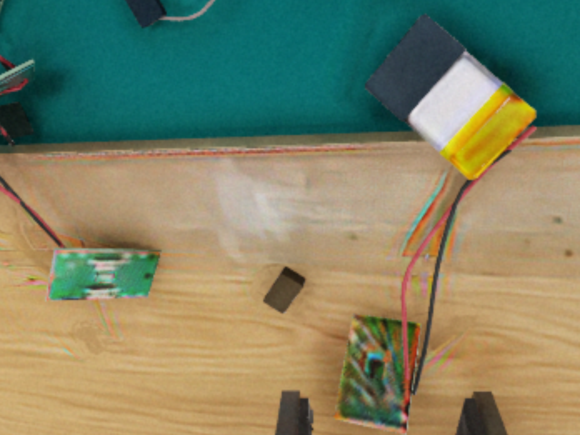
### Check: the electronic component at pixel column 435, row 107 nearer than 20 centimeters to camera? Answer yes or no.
Yes

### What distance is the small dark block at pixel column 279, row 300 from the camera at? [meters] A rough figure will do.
0.14 meters

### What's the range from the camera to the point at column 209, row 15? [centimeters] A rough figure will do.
12 centimeters

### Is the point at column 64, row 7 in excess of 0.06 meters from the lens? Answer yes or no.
Yes

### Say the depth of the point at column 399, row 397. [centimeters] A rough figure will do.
12 centimeters

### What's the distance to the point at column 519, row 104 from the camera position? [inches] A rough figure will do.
4 inches

